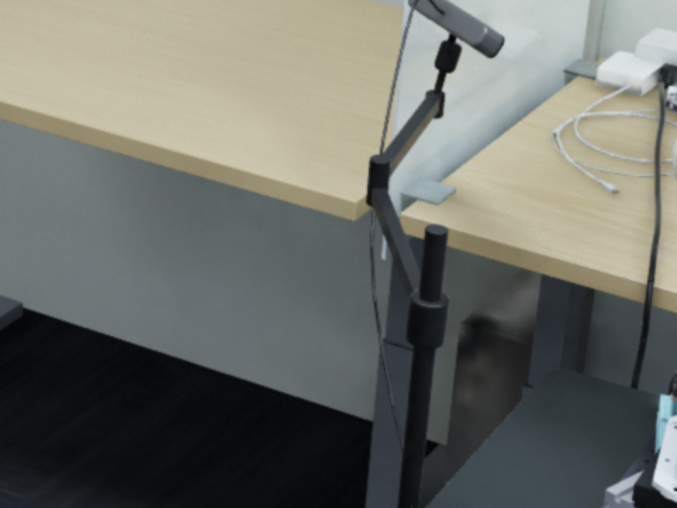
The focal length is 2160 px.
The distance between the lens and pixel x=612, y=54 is eleven feet.
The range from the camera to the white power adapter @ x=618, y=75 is eleven feet.
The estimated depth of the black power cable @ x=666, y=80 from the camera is eleven feet.
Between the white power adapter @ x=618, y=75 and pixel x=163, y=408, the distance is four feet.
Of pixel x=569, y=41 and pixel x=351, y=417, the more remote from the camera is pixel x=351, y=417.
